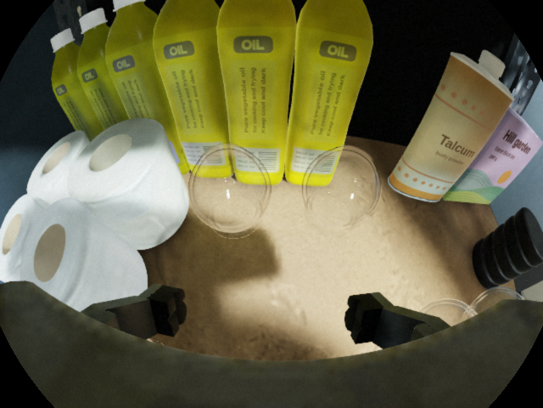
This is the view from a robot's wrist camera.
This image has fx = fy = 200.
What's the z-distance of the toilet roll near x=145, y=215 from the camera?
15.5 centimetres.
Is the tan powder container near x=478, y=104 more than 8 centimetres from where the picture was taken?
Yes.
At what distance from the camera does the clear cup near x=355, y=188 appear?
14.6 centimetres.
